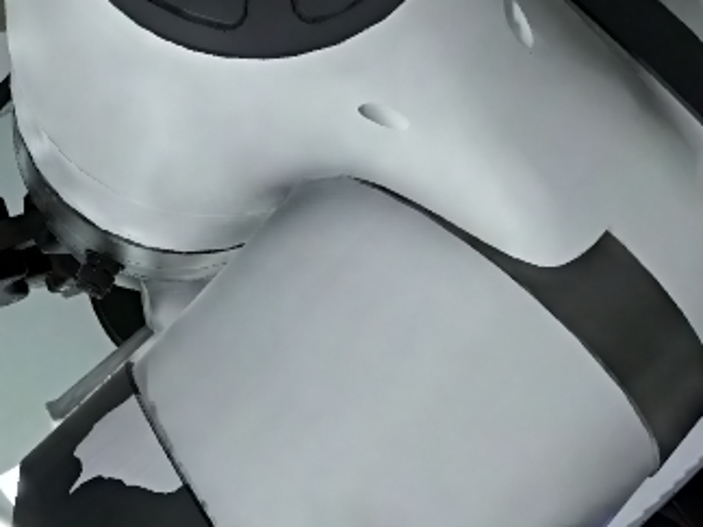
- Estimate the camera's range to the surface at 350,40. (Unit: millimetres)
- Around 271mm
- Determine the distance from the surface at 671,393 to the surface at 523,76. (Unit: millimetres)
- Around 71mm
- what is distance of the surface at 66,24 to the camera
(Unit: millimetres)
- Around 286mm
- the depth at the surface at 250,463 (millimetres)?
- Around 291mm
- From where this photo was taken, how far away is the surface at 671,393 (millimetres)?
- Around 319mm
